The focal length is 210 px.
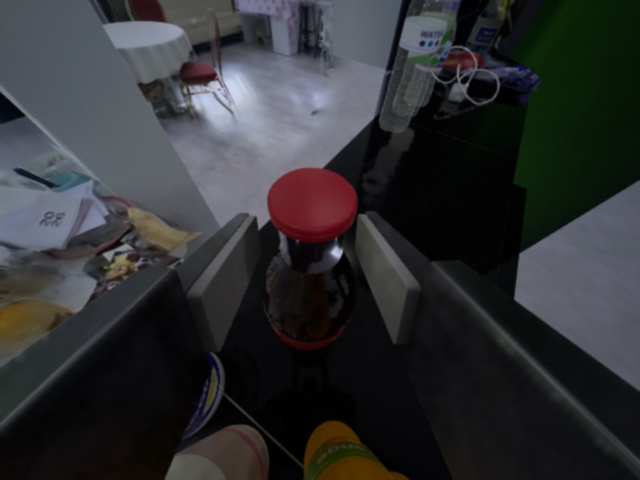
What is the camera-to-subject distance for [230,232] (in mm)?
67

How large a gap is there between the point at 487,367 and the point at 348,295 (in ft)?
0.247

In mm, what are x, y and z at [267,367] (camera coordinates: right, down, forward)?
(-53, 129, 211)

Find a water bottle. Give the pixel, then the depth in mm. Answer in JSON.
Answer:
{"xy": [433, 16], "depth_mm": 312}

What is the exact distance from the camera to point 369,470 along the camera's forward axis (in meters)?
0.089

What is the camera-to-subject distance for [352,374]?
0.690ft

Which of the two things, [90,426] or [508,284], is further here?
[508,284]

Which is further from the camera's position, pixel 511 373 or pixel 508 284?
pixel 508 284

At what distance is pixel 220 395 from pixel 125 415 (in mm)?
215

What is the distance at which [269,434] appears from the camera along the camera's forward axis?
0.183 meters

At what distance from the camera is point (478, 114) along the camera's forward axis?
1.761ft

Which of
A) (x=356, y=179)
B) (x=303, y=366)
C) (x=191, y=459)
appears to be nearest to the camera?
(x=191, y=459)

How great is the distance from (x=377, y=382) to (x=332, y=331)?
14.5 cm

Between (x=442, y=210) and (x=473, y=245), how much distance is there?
7.1 cm

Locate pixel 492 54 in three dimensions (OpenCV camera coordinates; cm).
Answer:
(60.8, -65.4, 73.7)

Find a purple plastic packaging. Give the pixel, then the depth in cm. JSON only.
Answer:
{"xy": [529, 80], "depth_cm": 61.2}

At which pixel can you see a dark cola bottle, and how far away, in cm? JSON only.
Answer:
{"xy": [309, 324], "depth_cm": 9.8}

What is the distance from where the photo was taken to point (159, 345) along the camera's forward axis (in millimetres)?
34

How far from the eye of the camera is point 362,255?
0.261ft

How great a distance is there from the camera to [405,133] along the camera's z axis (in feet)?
1.547
